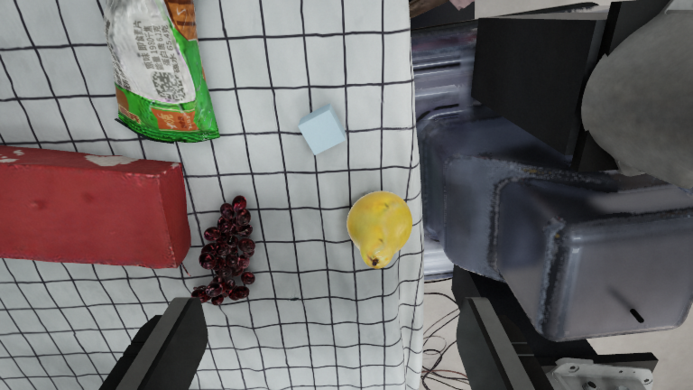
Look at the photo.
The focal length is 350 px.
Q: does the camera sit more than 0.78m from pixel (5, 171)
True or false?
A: false
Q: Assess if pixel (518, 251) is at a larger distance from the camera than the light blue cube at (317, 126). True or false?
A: true
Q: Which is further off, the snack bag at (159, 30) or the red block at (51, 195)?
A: I think the red block.
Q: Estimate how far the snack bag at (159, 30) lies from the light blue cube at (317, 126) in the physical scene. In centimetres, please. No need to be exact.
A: ~16cm
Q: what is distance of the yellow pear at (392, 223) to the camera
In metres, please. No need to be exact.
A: Roughly 0.37m from the viewpoint.
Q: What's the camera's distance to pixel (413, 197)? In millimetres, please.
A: Roughly 445mm from the viewpoint.
